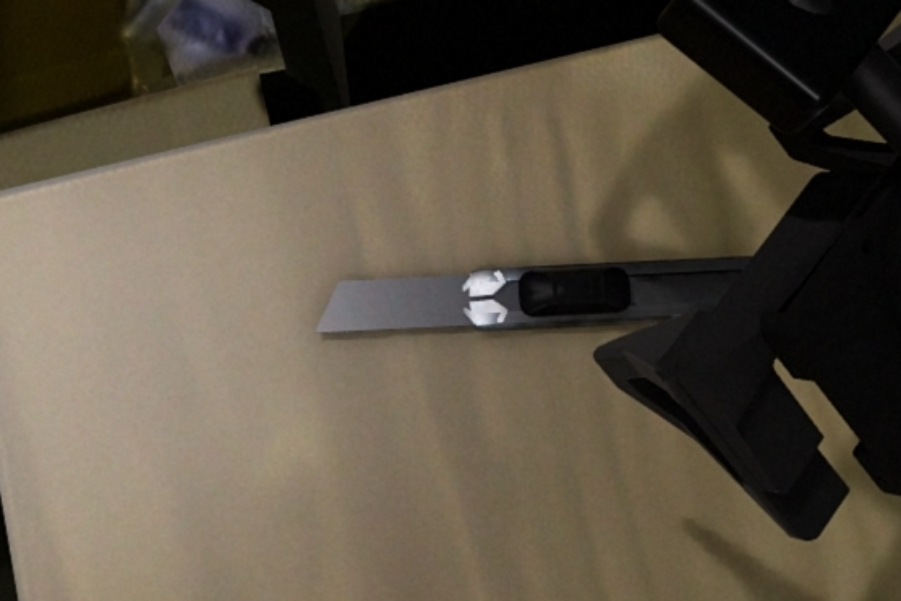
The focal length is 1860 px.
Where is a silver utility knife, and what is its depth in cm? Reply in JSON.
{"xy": [590, 306], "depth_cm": 63.5}
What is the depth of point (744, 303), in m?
0.454
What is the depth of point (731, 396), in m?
0.447
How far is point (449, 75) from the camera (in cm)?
135.3
